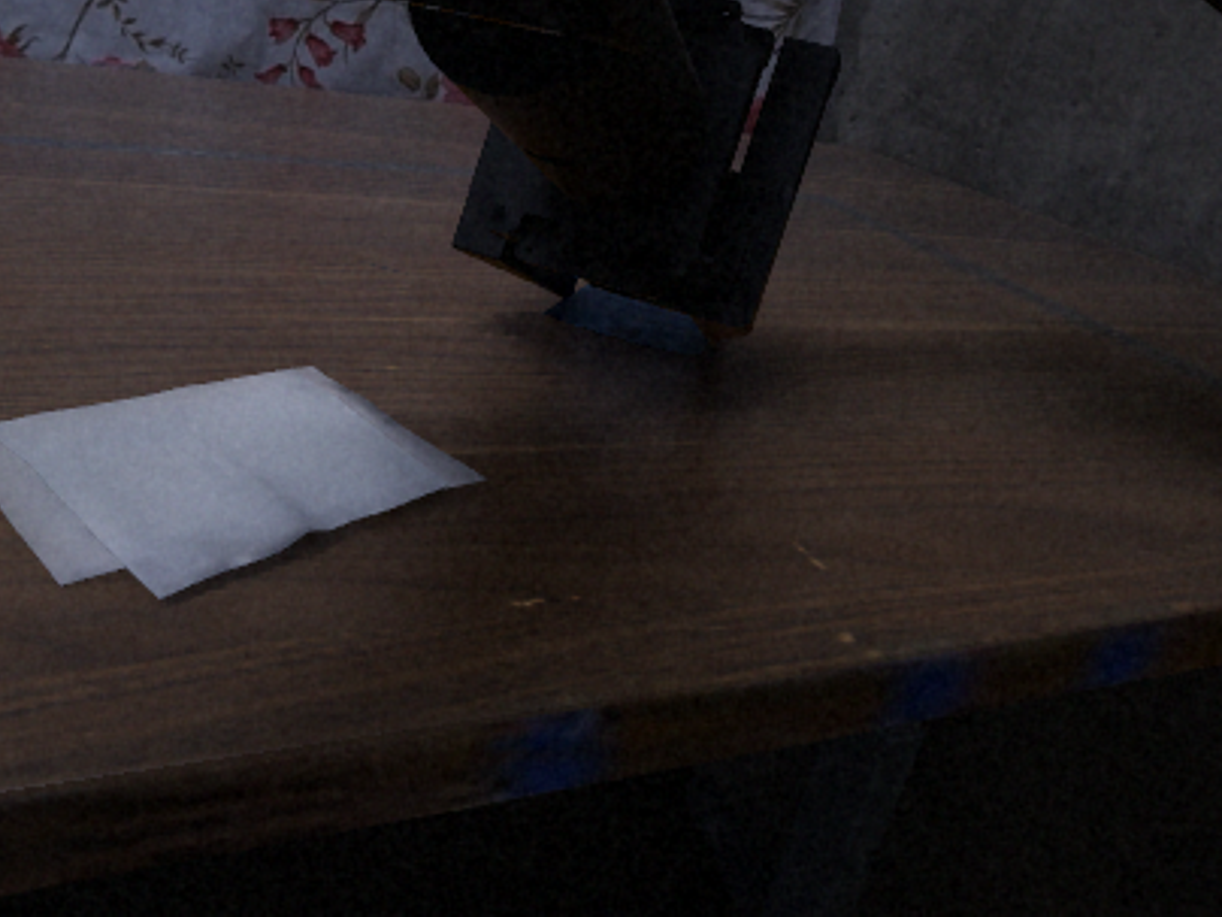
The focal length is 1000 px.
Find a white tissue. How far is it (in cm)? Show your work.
Location: (52, 473)
Edges: (9, 522), (433, 444)
Size in the image = sqrt((433 - 9)^2 + (522 - 444)^2) = 431 px
Actual size ≈ 10.9 cm
Depth = focal length * actual size / size in the image = 1000 * 10.9 / 431 = 25.3 cm
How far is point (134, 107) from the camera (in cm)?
64.9
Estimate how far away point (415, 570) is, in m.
0.239
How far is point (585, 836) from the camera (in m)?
1.279
